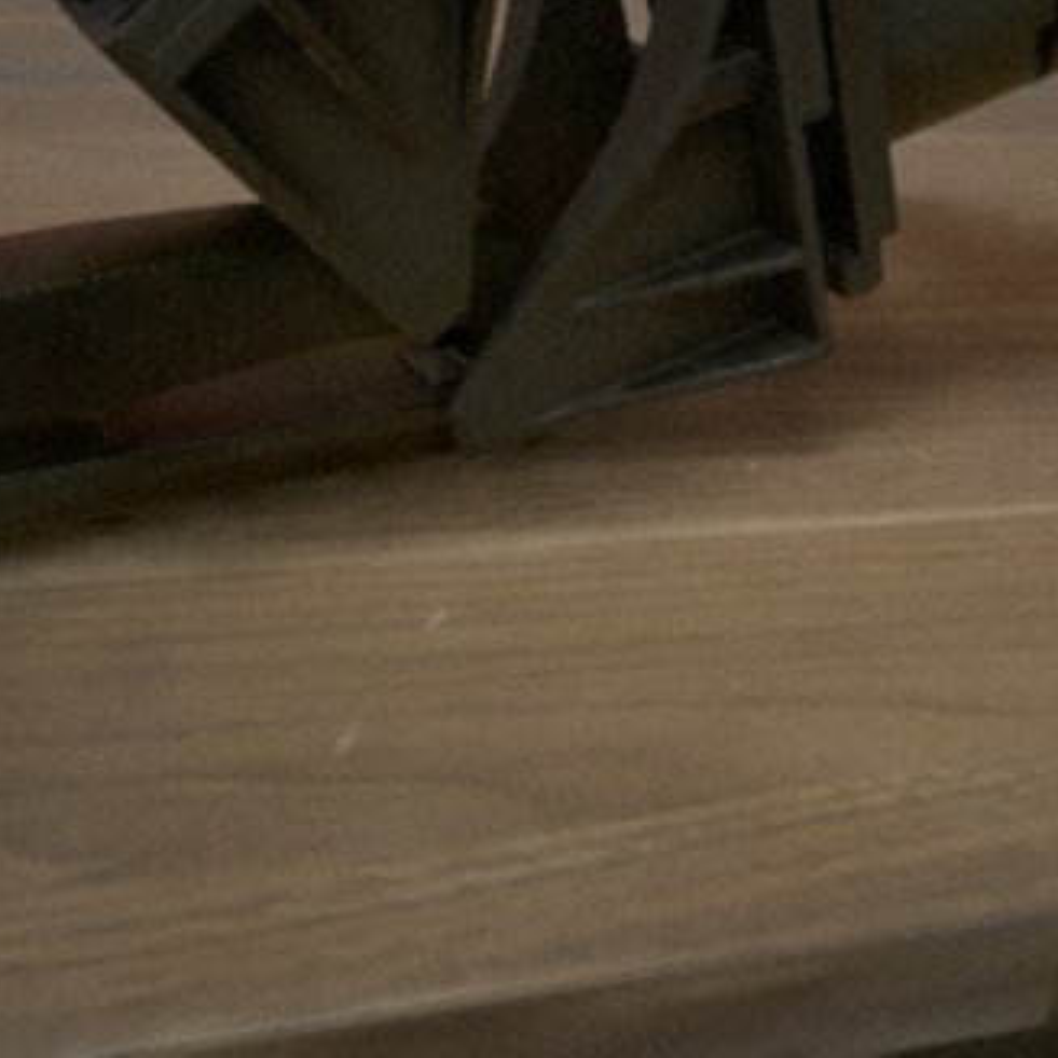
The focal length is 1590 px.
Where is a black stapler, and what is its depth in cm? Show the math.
Pixel: (166, 305)
Edge pixels: (85, 223), (134, 520)
Span in pixels = √((134 − 85)² + (520 − 223)²) = 301 px
True span ≈ 5.5 cm
Depth = focal length × true span ÷ span in pixels = 1590 × 5.5 ÷ 301 = 29.1 cm
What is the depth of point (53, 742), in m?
0.236
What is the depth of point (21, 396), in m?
0.274
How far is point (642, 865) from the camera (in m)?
0.223
